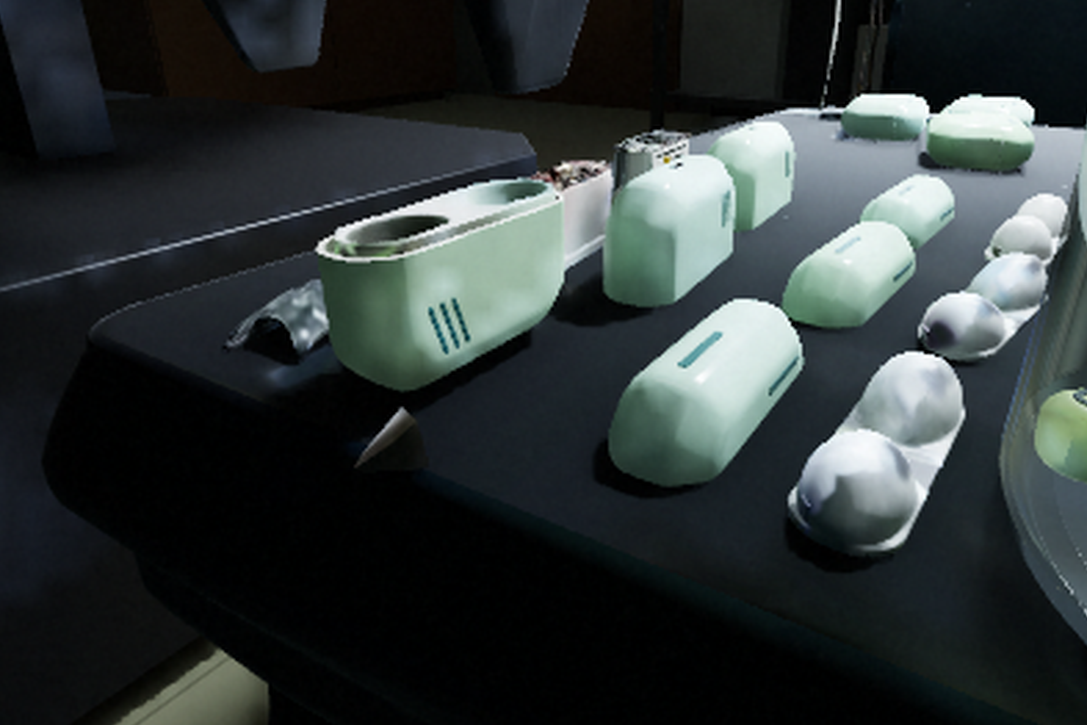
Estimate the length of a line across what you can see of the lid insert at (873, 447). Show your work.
Physical size ≈ 1.7 cm
Opposite edges: (838, 430), (934, 478)
Apparent size = √((934 - 838)² + (478 - 430)²) = 107 px
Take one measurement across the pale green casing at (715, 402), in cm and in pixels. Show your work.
Physical size ≈ 2.1 cm
Opposite edges: (659, 357), (752, 431)
Apparent size = √((752 - 659)² + (431 - 357)²) = 119 px
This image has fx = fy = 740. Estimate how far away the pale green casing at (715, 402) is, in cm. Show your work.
Depth = focal length · physical size / apparent size = 740 · 2.1 / 119 = 13.1 cm
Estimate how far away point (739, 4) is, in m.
1.930
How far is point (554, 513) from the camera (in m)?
0.111
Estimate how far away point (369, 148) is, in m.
0.559
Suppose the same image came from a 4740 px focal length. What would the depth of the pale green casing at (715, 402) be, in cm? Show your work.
Depth = focal length · physical size / apparent size = 4740 · 2.1 / 119 = 83.6 cm
